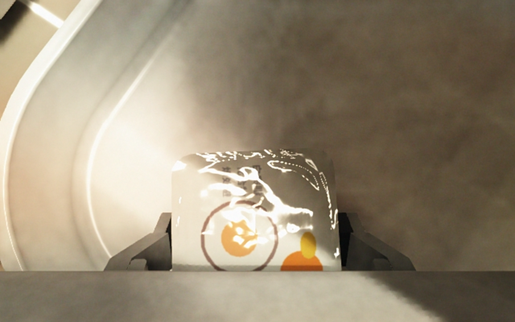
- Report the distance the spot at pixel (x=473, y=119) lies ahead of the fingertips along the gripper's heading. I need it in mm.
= 55
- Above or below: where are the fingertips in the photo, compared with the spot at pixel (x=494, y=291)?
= above
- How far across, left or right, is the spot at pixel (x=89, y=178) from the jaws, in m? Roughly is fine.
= left 0.09
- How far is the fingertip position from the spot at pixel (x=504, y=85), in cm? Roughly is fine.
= 16
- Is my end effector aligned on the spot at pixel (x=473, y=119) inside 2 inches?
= no
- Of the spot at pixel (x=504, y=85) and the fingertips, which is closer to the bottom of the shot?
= the fingertips
